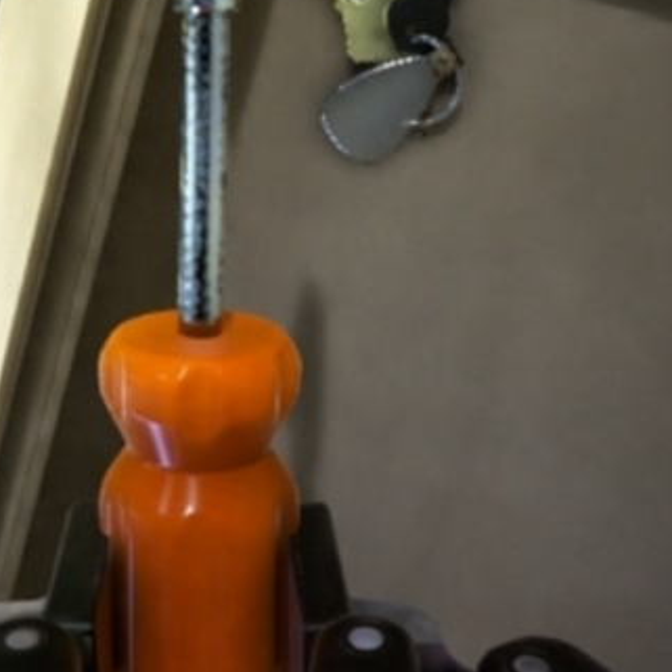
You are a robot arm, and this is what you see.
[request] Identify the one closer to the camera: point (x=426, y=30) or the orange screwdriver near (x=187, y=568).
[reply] orange screwdriver near (x=187, y=568)
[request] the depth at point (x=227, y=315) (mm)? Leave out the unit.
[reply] 173
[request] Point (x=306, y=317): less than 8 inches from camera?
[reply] no
